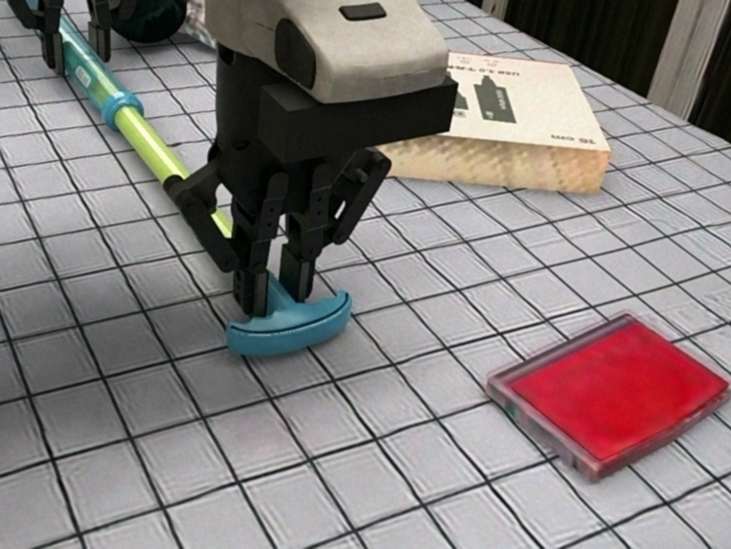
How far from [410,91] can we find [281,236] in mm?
245

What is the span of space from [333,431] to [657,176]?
41.8cm

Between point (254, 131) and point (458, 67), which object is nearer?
point (254, 131)

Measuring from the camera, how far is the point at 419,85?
399mm

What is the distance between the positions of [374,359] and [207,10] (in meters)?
0.217

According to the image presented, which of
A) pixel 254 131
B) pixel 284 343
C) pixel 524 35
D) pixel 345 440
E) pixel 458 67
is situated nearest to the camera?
pixel 254 131

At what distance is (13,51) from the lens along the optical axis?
0.820m

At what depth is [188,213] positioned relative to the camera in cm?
46.5

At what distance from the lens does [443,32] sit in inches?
38.73

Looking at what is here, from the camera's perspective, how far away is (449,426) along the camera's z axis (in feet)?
1.625

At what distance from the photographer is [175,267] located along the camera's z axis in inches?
22.96

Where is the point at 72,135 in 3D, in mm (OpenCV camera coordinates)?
(-228, -108, 706)

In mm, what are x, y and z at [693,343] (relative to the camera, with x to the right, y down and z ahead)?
(207, 44, 583)

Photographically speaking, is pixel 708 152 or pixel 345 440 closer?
pixel 345 440

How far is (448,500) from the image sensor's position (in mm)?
453

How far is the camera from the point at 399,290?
1.941ft

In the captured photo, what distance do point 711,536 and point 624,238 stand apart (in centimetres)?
27.3

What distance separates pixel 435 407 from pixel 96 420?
181 mm

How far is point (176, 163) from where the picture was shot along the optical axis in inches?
25.40

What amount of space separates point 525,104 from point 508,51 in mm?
223

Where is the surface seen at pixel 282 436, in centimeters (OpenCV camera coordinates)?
(-4.3, 8.4, 47.5)

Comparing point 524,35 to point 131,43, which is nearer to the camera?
point 131,43

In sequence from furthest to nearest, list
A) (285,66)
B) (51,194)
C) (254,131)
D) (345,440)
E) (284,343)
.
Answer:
(51,194), (284,343), (345,440), (254,131), (285,66)
